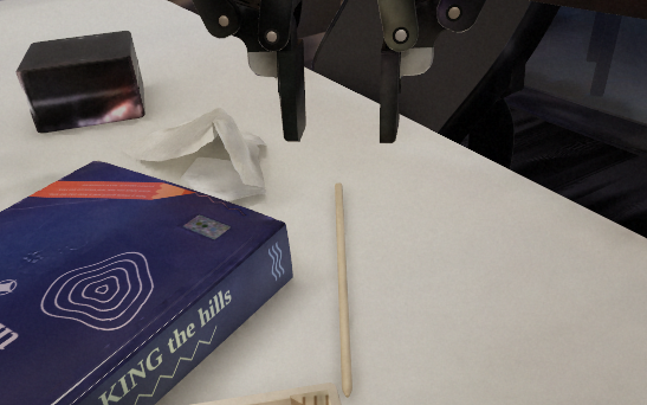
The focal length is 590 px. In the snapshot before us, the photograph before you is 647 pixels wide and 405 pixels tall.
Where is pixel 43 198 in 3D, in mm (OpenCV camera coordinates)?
(-198, -3, 400)

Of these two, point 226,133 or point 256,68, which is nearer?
point 256,68

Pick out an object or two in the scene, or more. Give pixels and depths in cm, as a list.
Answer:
- crumpled tissue (201, 173): 52.1 cm
- chopstick (345, 375): 30.7 cm
- black box (108, 79): 61.4 cm

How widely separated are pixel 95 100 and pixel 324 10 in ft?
5.277

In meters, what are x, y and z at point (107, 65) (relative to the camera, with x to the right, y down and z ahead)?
(-0.226, -0.141, 0.606)

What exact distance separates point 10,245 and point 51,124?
0.307 meters

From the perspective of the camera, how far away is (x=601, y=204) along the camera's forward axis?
6.129 feet

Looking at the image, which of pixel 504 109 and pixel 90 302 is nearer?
pixel 90 302

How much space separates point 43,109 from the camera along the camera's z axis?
0.609 meters

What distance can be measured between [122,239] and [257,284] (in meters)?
0.087

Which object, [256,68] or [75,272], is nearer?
[256,68]

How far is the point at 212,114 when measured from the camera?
1.702 ft

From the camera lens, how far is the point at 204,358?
0.324 metres

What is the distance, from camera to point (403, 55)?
0.228 meters

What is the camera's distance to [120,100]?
2.057 feet

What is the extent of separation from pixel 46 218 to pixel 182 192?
91mm

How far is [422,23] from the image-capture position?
0.222 metres

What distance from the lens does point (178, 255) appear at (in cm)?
33.8
